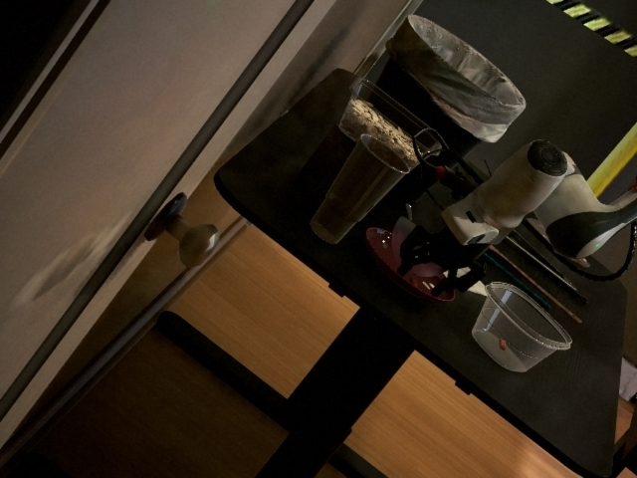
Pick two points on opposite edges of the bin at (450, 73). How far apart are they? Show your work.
Actual size: about 27.4 cm
Opposite edges: (398, 27), (509, 125)
Size in the image = sqrt((509 - 398)^2 + (125 - 27)^2) = 148 px
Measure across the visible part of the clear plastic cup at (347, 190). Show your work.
Actual size: about 18.6 cm
Opposite edges: (311, 227), (391, 148)
Size in the image = sqrt((391 - 311)^2 + (227 - 148)^2) = 112 px
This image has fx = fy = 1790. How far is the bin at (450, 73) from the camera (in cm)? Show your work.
Depth = focal length * actual size / size in the image = 1790 * 27.4 / 148 = 331.4 cm
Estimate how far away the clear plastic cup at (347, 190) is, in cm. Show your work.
Depth = focal length * actual size / size in the image = 1790 * 18.6 / 112 = 297.3 cm
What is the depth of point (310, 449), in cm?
300.9
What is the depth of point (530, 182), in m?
2.758
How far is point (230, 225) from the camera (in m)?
4.510
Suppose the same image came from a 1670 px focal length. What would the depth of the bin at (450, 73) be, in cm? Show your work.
Depth = focal length * actual size / size in the image = 1670 * 27.4 / 148 = 309.2 cm
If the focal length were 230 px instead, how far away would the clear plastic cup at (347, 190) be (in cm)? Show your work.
Depth = focal length * actual size / size in the image = 230 * 18.6 / 112 = 38.2 cm
